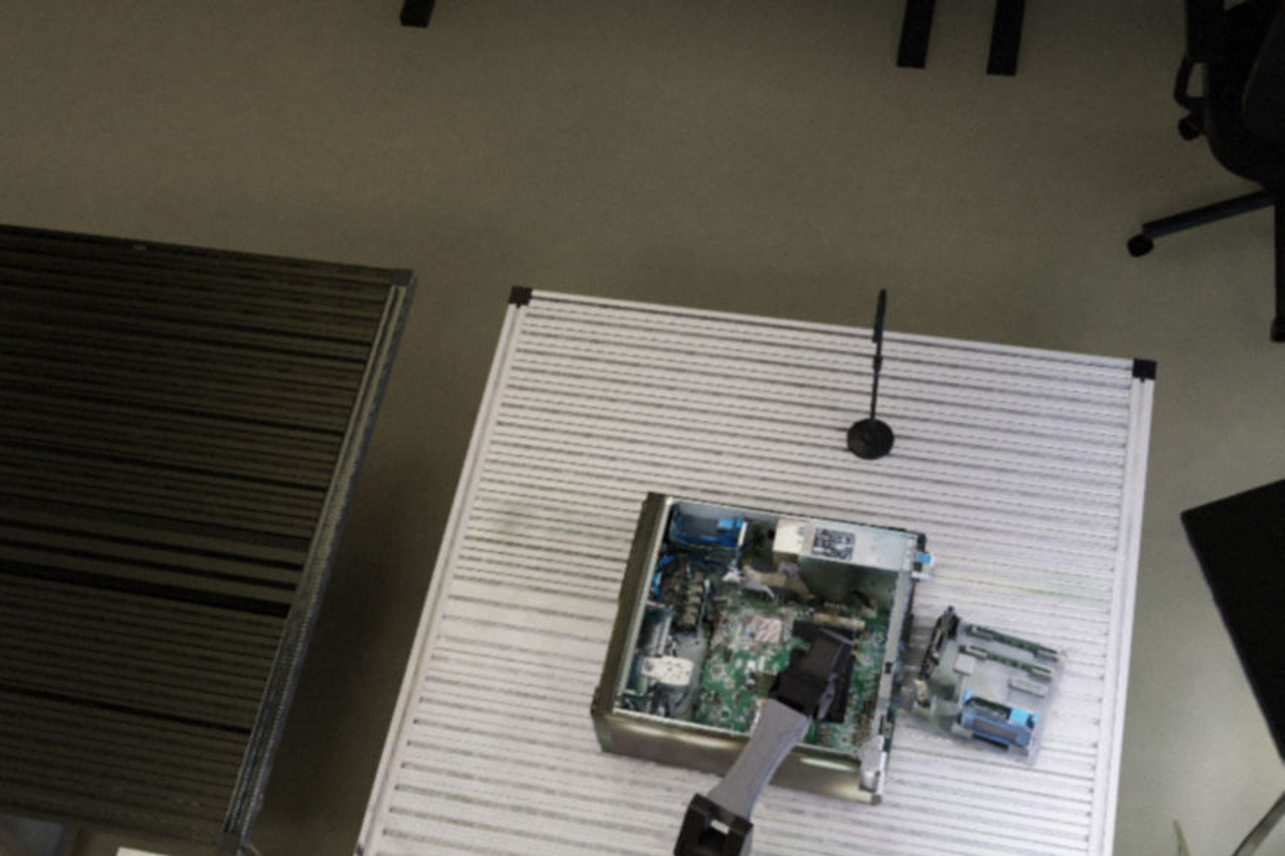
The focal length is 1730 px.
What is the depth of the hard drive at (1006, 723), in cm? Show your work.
Actual size ≈ 10.9 cm
Endpoints: (962, 709), (1030, 732)
Size in pixels = √((1030 − 962)² + (732 − 709)²) = 72 px
Distance from the camera = focal length × actual size / size in pixels = 1730 × 10.9 / 72 = 261.9 cm
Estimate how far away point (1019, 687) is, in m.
2.852
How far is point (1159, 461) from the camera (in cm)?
376.5
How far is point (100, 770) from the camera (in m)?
3.007
